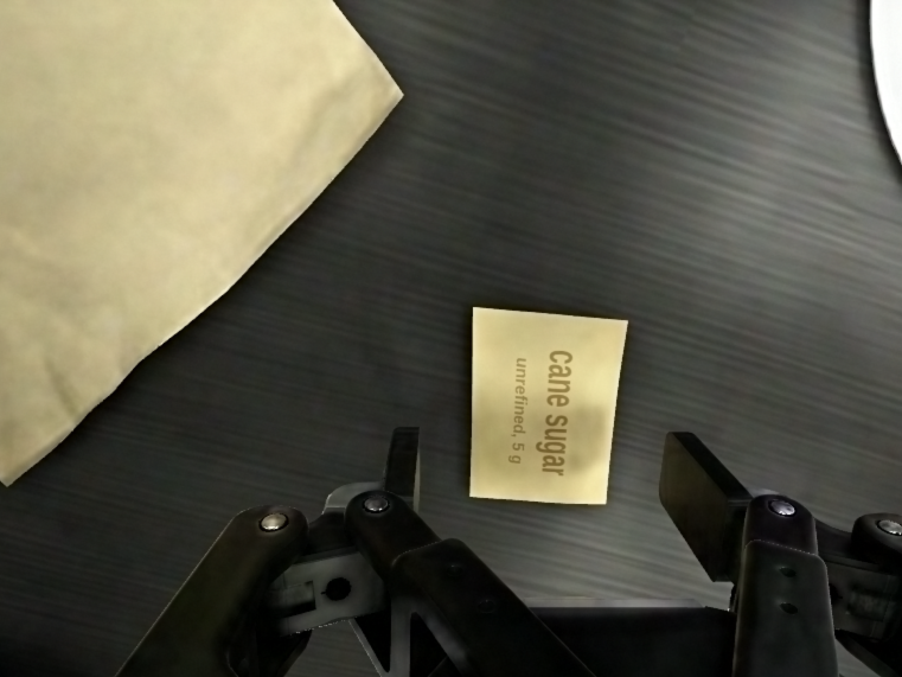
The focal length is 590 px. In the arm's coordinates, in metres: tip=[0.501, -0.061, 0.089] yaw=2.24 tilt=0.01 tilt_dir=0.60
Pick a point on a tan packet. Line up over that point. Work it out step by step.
Tan packet: pixel (532, 407)
Where the gripper would land: (529, 427)
Offset right in the picture ≈ 0.000 m
Offset up in the picture ≈ 0.006 m
Picture right, in the arm's axes = (cos(yaw), sin(yaw)) = (cos(2.24), sin(2.24)) = (-0.620, 0.784)
Picture up, in the arm's axes = (-sin(yaw), cos(yaw)) = (-0.784, -0.620)
Move = offset right × picture right + offset up × picture up = 0.000 × (-0.620, 0.784) + 0.006 × (-0.784, -0.620) = (-0.005, -0.004) m
New position = tip + move = (0.501, -0.061) + (-0.005, -0.004) = (0.496, -0.065) m
Length of the move = √((-0.005)² + (-0.004)²) = 0.006 m
Lined up before the move (within 0.02 m)? 0.006 < 0.02, so yes
